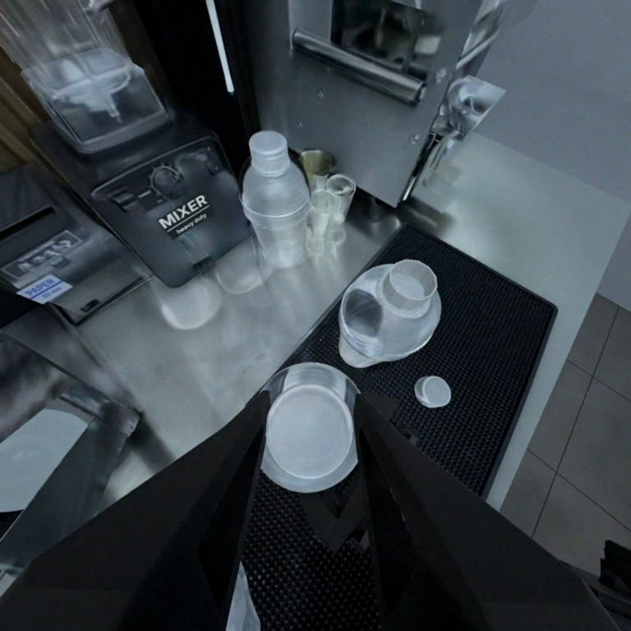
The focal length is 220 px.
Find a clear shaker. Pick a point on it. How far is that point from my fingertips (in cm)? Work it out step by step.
Where the fingertips would meet: pixel (312, 403), depth ≈ 10.8 cm
Clear shaker: pixel (283, 212), depth ≈ 27.9 cm
Ahead = object depth − fingertip depth = 27.9 − 10.8 = 17.1 cm
Right of the fingertips ≈ -3.9 cm
Down from the fingertips ≈ -17.2 cm
Straight-line distance = √(ahead² + right² + down²) = √(17.1² + (-3.9)² + (-17.2)²) = 24.6 cm
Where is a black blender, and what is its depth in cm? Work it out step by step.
Position in the image: (129, 186)
Edges: (101, 219), (203, 124)
Size in the image = √((203 − 101)² + (219 − 124)²) = 139 px
Real size ≈ 17.6 cm
Distance from the camera = focal length × real size ÷ size in the image = 220 × 17.6 ÷ 139 = 27.9 cm
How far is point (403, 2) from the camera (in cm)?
22.9
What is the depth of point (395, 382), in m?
0.323
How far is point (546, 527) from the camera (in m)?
0.976
